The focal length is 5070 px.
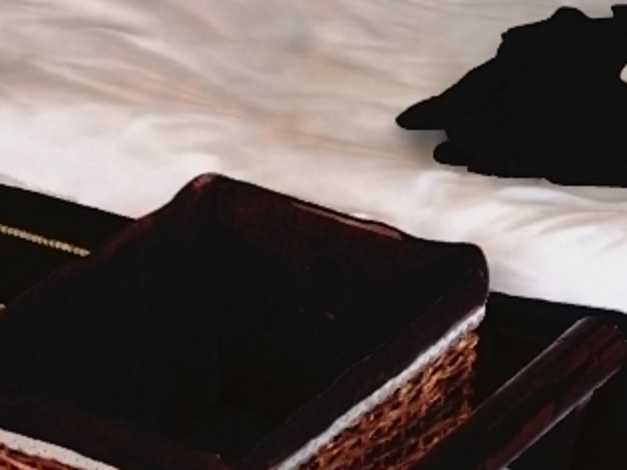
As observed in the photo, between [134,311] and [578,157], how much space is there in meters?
0.464

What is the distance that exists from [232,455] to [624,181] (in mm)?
450

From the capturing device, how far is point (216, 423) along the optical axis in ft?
15.007

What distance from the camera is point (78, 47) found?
4.871 metres

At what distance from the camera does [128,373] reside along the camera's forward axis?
4479mm

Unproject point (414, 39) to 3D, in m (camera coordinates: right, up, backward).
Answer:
(0.098, 0.190, -4.919)

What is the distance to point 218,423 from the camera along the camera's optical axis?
4.574 meters

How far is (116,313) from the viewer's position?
174.93 inches

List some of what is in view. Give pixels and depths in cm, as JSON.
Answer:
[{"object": "rectangular basket", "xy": [214, 301], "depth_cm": 457.0}]

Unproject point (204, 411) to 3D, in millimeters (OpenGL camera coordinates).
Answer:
(-99, -159, -4593)

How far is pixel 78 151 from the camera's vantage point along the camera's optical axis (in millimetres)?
4686

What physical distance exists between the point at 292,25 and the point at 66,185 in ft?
1.218

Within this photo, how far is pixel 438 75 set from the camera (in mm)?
4837

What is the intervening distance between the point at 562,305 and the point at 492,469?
0.278m

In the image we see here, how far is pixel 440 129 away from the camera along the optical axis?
470.7 centimetres
